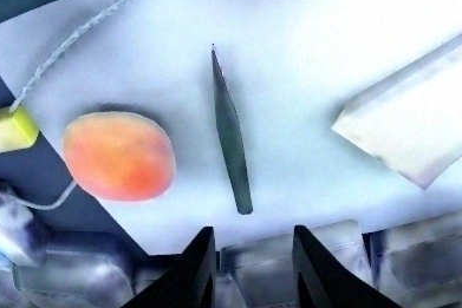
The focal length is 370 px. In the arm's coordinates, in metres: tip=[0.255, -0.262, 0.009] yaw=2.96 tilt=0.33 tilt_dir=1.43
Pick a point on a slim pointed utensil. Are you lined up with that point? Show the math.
Slim pointed utensil: at (234, 154)
Where the gripper would land: (248, 89)
Offset right in the picture ~ -0.007 m
Offset up in the picture ~ -0.040 m
Picture right, in the arm's axes = (cos(yaw), sin(yaw)) = (cos(2.96), sin(2.96)) = (-0.984, 0.181)
Picture up, in the arm's axes = (-sin(yaw), cos(yaw)) = (-0.181, -0.984)
Move = offset right * picture right + offset up * picture up = -0.007 * (-0.984, 0.181) + (-0.040) * (-0.181, -0.984) = (0.014, 0.038) m
Target = tip + move = (0.255, -0.262) + (0.014, 0.038) = (0.269, -0.224) m
Length of the move = sqrt(0.014**2 + 0.038**2) = 0.040 m
Lined up (within 0.02 m)? 0.040 >= 0.02, so no
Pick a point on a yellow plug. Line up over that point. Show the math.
Yellow plug: at (0, 122)
Where the gripper would land: (248, 89)
Offset right in the picture ~ -0.129 m
Offset up in the picture ~ -0.004 m
Picture right, in the arm's axes = (cos(yaw), sin(yaw)) = (cos(2.96), sin(2.96)) = (-0.984, 0.181)
Picture up, in the arm's axes = (-sin(yaw), cos(yaw)) = (-0.181, -0.984)
Move = offset right * picture right + offset up * picture up = -0.129 * (-0.984, 0.181) + (-0.004) * (-0.181, -0.984) = (0.128, -0.019) m
Target = tip + move = (0.255, -0.262) + (0.128, -0.019) = (0.383, -0.281) m
Length of the move = sqrt(0.128**2 + (-0.019)**2) = 0.129 m
Lined up to begin with (within 0.02 m)? 0.129 >= 0.02, so no
